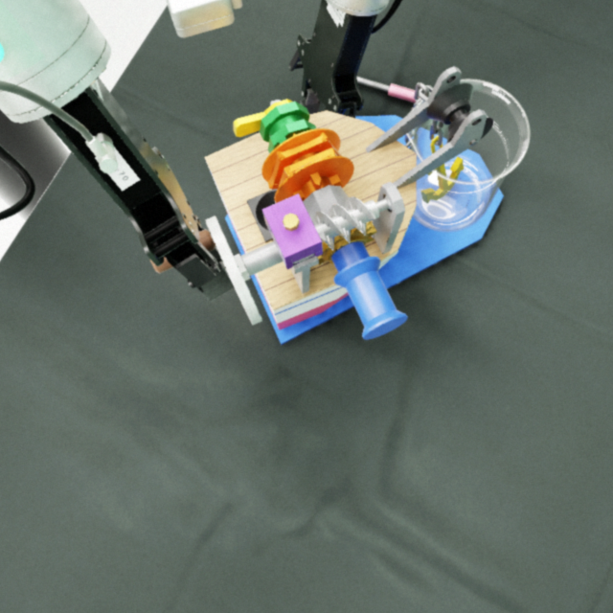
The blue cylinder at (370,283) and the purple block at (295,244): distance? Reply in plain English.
About 67 mm apart.

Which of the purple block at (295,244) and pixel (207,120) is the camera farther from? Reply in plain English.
Pixel (207,120) is deeper.

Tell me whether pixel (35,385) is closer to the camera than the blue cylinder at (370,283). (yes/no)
no

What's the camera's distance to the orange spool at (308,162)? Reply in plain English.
It's roughly 416 mm from the lens.

